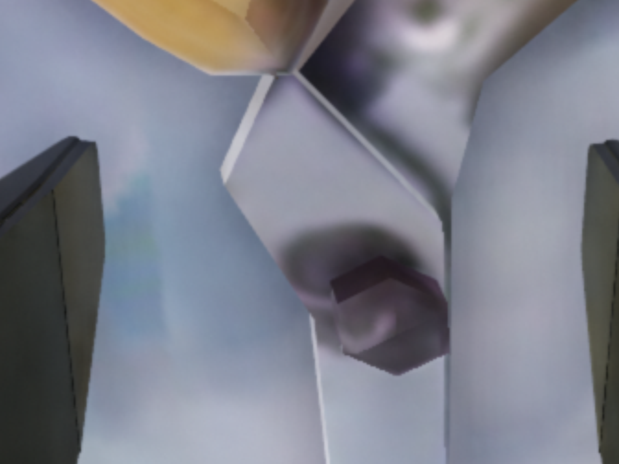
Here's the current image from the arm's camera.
Prompt: Which one is closer up, the point at (157, 175) or the point at (30, 317)?
Response: Depth-wise, of the point at (157, 175) and the point at (30, 317), the nearer is the point at (30, 317).

Prompt: What is the true 3D distance from the brown handled scissors at pixel (391, 72) to the point at (573, 46)?
Response: The estimated distance from the point at (573, 46) to the brown handled scissors at pixel (391, 72) is 21 millimetres.

Prompt: Give me the depth of the brown handled scissors at pixel (391, 72).
Response: The brown handled scissors at pixel (391, 72) lies at roughly 86 millimetres from the camera.

Prompt: What depth would a depth sensor at the camera report for the point at (330, 188)?
Response: In camera coordinates, the point at (330, 188) has a depth of 90 millimetres.

